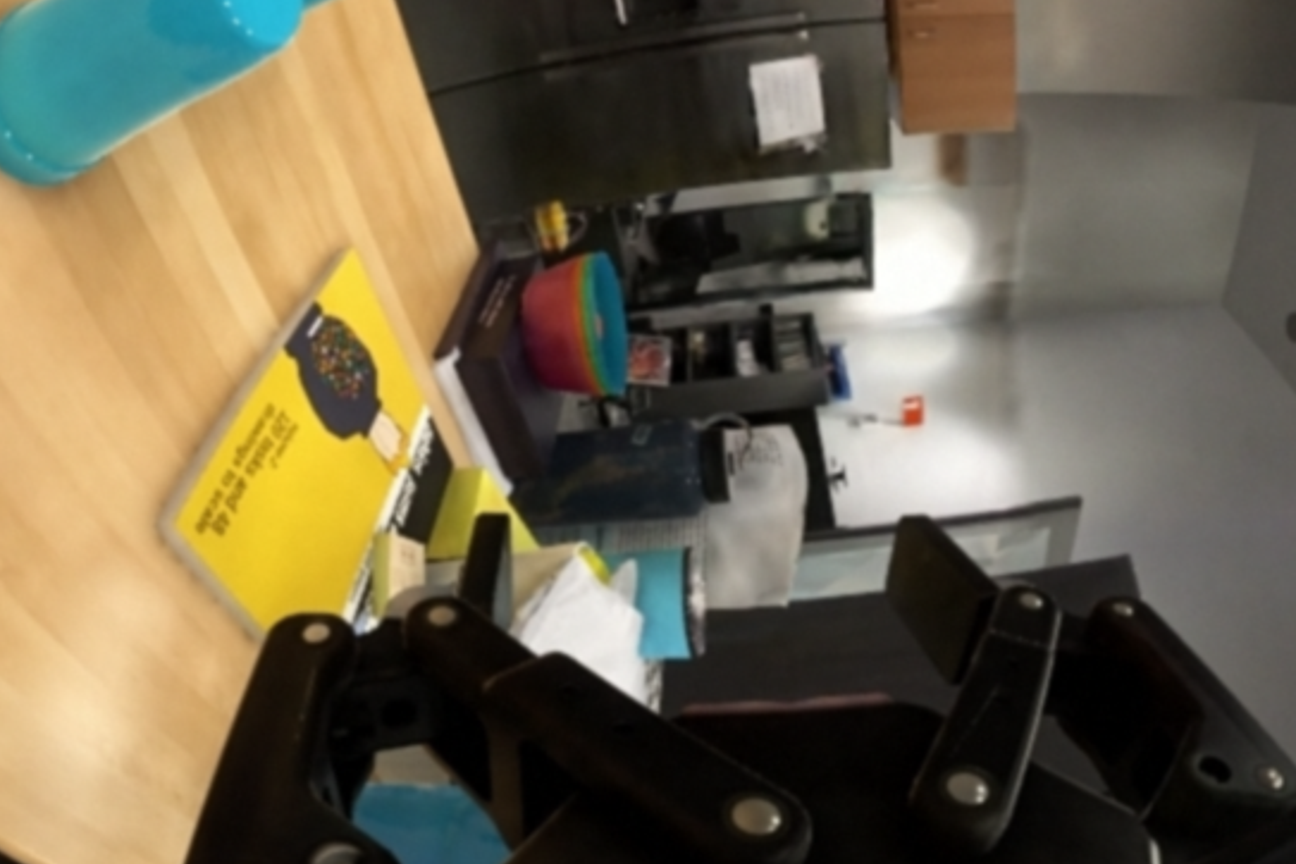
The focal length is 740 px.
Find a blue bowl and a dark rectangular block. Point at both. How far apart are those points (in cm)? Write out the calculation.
Blue bowl: pixel (616, 359), depth ≈ 68.0 cm
Dark rectangular block: pixel (514, 402), depth ≈ 57.1 cm
Offset across the image ≈ 9.1 cm
Depth offset = 68.0 - 57.1 = 10.9 cm
Straight-line distance = sqrt(offset across the image^2 + depth offset^2) = sqrt(9.1^2 + 10.9^2) = 14.2 cm
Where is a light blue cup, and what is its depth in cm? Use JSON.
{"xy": [180, 46], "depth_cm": 16.9}
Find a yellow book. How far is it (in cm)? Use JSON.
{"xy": [263, 507], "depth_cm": 32.1}
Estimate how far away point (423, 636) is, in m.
0.101
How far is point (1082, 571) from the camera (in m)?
1.048
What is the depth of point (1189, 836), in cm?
6.5
